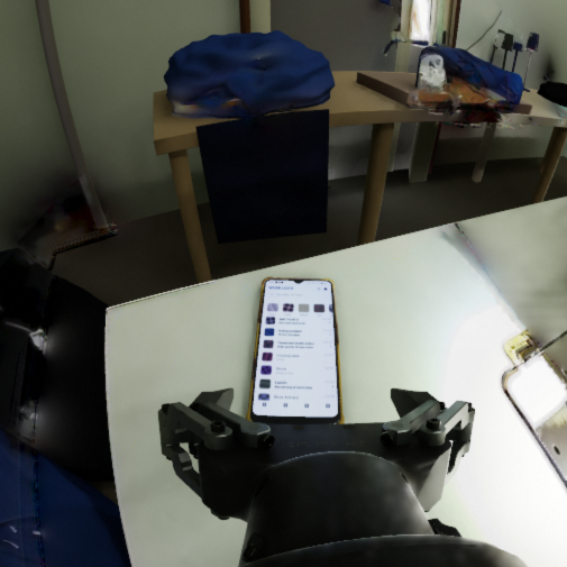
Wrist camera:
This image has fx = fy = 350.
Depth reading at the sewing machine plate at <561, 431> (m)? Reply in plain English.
The sewing machine plate at <561, 431> lies at roughly 0.230 metres from the camera.
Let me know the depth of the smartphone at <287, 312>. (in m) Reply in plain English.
The smartphone at <287, 312> appears at a camera distance of 0.334 metres.
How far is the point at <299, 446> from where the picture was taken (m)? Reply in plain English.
The distance between the lens and the point at <299, 446> is 0.114 metres.
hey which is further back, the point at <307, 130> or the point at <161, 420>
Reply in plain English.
Between the point at <161, 420> and the point at <307, 130>, the one that lies farther from the camera is the point at <307, 130>.
